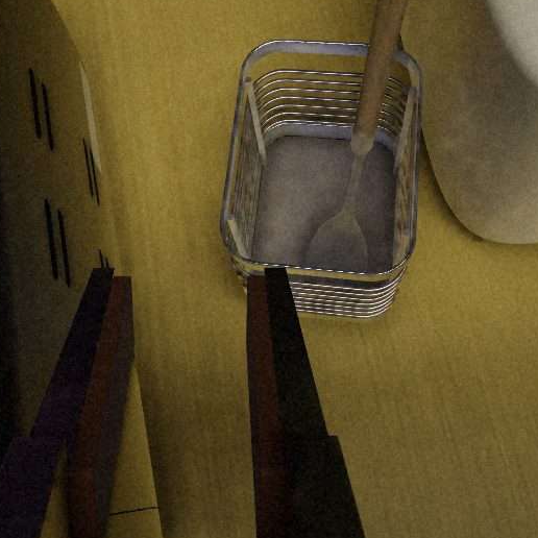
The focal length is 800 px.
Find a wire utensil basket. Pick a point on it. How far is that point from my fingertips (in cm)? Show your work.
Where the fingertips would meet: at (190, 310), depth ≈ 14.3 cm
Wire utensil basket: at (306, 196), depth ≈ 41.1 cm
Forward = object depth − fingertip depth = 41.1 − 14.3 = 26.8 cm
Right of the fingertips ≈ 5.0 cm
Down from the fingertips ≈ -0.6 cm
Total distance = √(forward² + right² + down²) = √(26.8² + 5.0² + (-0.6)²) = 27.3 cm
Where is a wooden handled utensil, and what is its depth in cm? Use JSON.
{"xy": [324, 249], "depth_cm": 37.9}
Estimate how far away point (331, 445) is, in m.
0.093
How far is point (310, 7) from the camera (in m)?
0.465
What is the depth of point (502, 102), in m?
0.285
